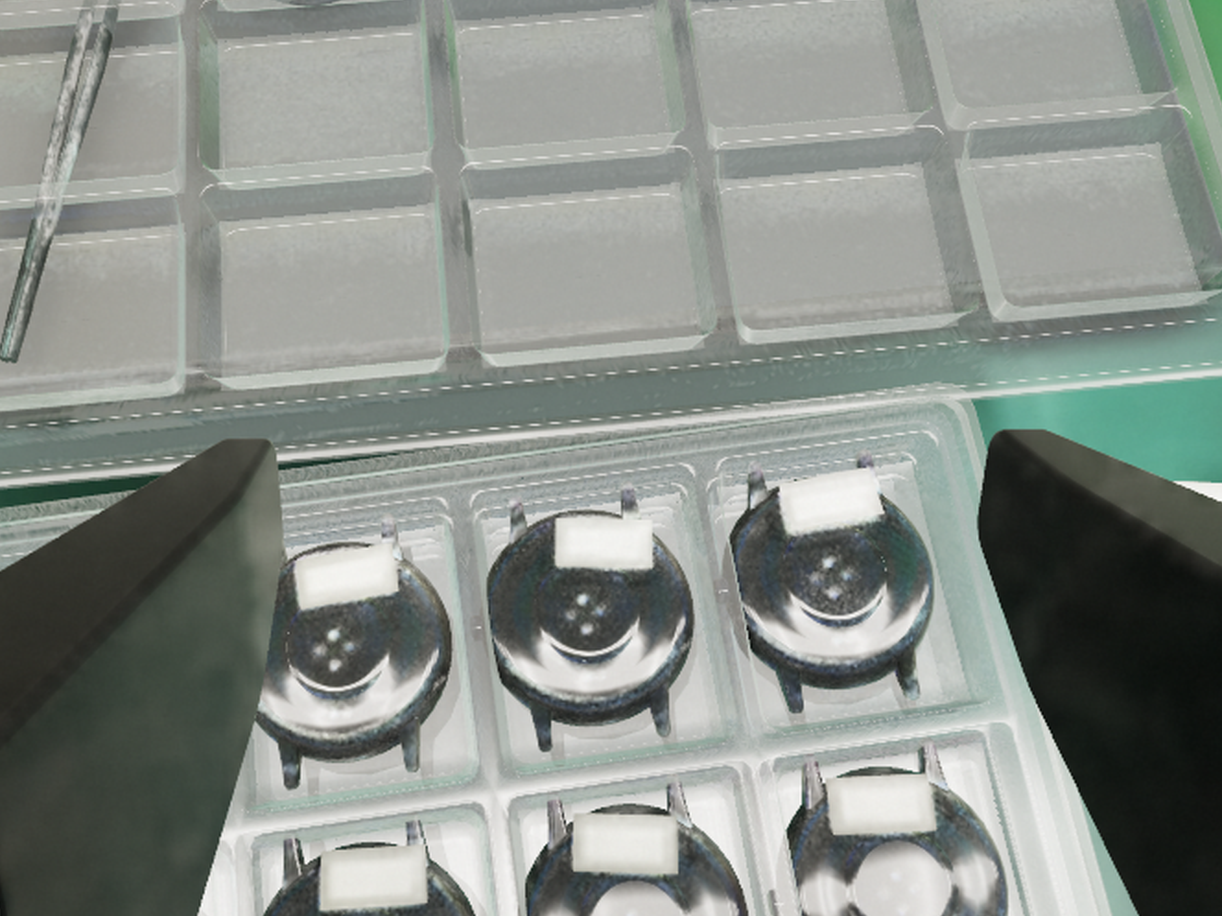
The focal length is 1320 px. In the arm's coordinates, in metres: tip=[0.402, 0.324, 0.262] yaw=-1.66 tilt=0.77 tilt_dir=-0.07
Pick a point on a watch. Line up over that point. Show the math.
Watch: at (660, 892)
Spot straight below the gripper: (578, 703)
Error right in the image: about 0.015 m
Error up in the image: about -0.036 m
Image right, in the arm's axes = (cos(yaw), sin(yaw)) = (cos(-1.66), sin(-1.66)) = (-0.089, -0.996)
Image up, in the arm's axes = (-sin(yaw), cos(yaw)) = (0.996, -0.089)
Move = error right * image right + error up * image up = 0.015 * (-0.089, -0.996) + (-0.036) * (0.996, -0.089) = (-0.037, -0.012) m
New position = tip + move = (0.402, 0.324) + (-0.037, -0.012) = (0.365, 0.312) m
Distance to move = sqrt((-0.037)^2 + (-0.012)^2) = 0.039 m
Lined up before moving (within 0.02 m)? 0.039 >= 0.02, so no
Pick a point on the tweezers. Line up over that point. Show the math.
Tweezers: at (56, 170)
Spot straight below the gripper: (578, 703)
Error right in the image: about -0.124 m
Error up in the image: about 0.130 m
Image right, in the arm's axes = (cos(yaw), sin(yaw)) = (cos(-1.66), sin(-1.66)) = (-0.089, -0.996)
Image up, in the arm's axes = (-sin(yaw), cos(yaw)) = (0.996, -0.089)
Move = error right * image right + error up * image up = -0.124 * (-0.089, -0.996) + 0.130 * (0.996, -0.089) = (0.141, 0.112) m
New position = tip + move = (0.402, 0.324) + (0.141, 0.112) = (0.543, 0.436) m
Distance to move = sqrt(0.141^2 + 0.112^2) = 0.180 m
Lined up before moving (within 0.02 m)? 0.180 >= 0.02, so no
